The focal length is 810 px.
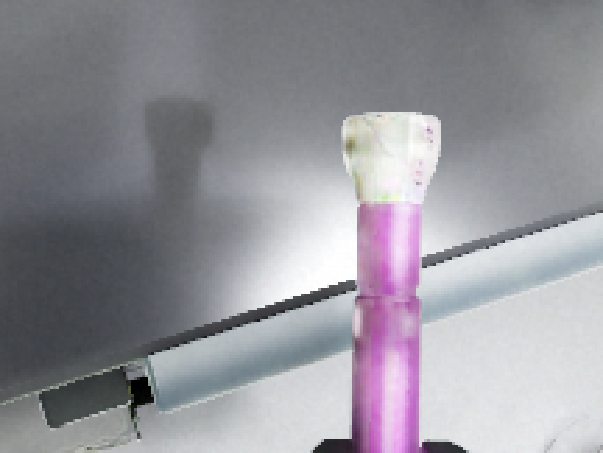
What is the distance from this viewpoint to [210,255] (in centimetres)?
16.1

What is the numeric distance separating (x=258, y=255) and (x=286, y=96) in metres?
0.033

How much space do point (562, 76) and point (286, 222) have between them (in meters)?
0.071

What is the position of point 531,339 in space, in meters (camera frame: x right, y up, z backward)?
(0.067, -0.033, -0.235)

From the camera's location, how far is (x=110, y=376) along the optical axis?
16.1cm

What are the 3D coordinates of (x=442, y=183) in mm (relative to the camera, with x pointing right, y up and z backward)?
(30, 9, -174)

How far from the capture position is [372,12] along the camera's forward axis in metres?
0.169

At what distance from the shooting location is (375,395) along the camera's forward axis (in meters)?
0.102

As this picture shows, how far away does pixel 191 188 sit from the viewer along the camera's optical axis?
160 mm

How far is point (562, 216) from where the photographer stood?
182 millimetres

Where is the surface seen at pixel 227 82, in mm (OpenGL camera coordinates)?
(-15, 29, -162)

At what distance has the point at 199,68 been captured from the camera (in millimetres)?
160

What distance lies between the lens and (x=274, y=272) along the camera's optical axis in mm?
165

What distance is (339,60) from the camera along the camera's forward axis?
0.550 ft
